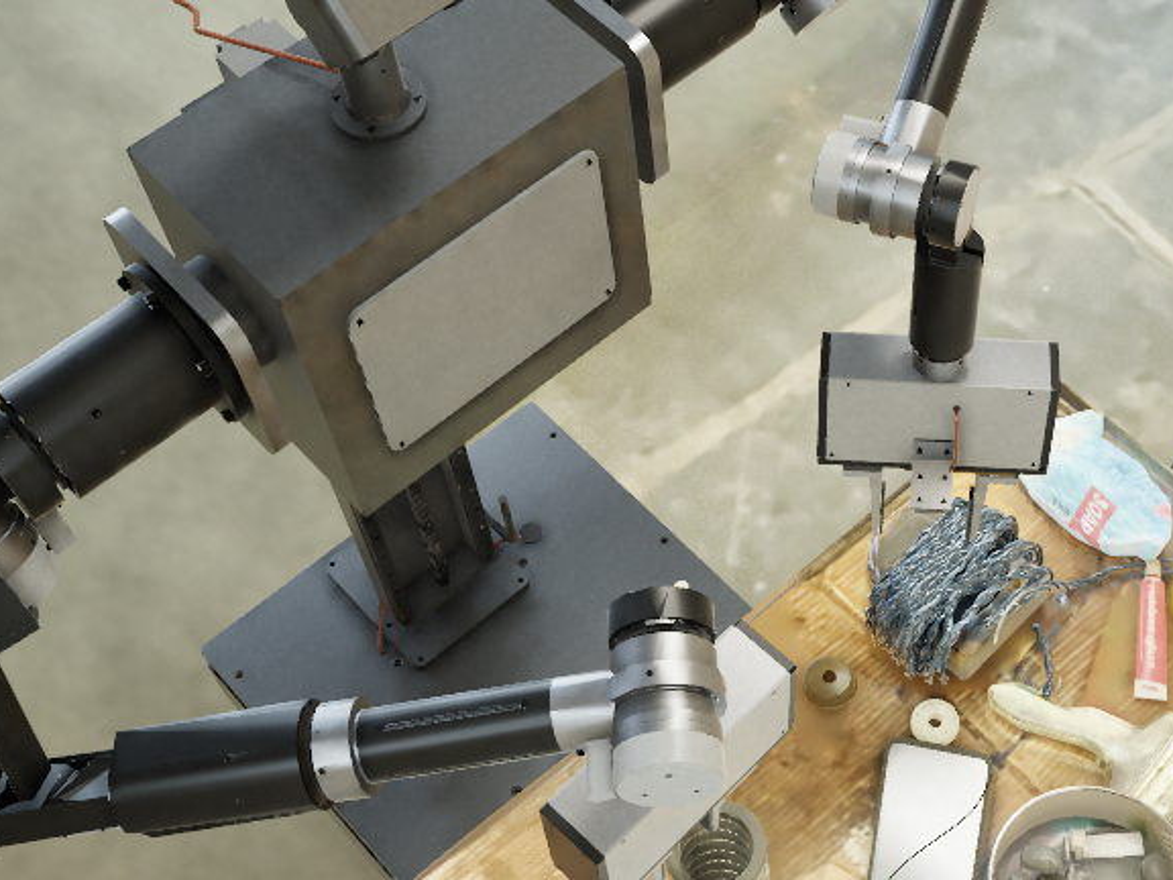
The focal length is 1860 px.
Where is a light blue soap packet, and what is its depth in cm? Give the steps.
Location: (1090, 475)
Opposite edges: (1061, 523), (1139, 462)
Apparent size = √((1139 - 1061)² + (523 - 462)²) = 99 px
Actual size ≈ 8.3 cm
Distance from the camera = focal length · actual size / apparent size = 1860 · 8.3 / 99 = 155.9 cm
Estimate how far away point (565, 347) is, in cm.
148.9
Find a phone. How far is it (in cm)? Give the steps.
Location: (925, 830)
Opposite edges: (877, 807), (983, 822)
Apparent size = √((983 - 877)² + (822 - 807)²) = 107 px
Actual size ≈ 7.8 cm
Distance from the camera = focal length · actual size / apparent size = 1860 · 7.8 / 107 = 135.6 cm
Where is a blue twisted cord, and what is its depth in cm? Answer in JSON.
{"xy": [937, 597], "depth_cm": 139.1}
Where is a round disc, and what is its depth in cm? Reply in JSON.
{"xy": [813, 679], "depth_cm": 143.3}
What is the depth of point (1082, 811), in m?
1.357
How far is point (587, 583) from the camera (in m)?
2.204
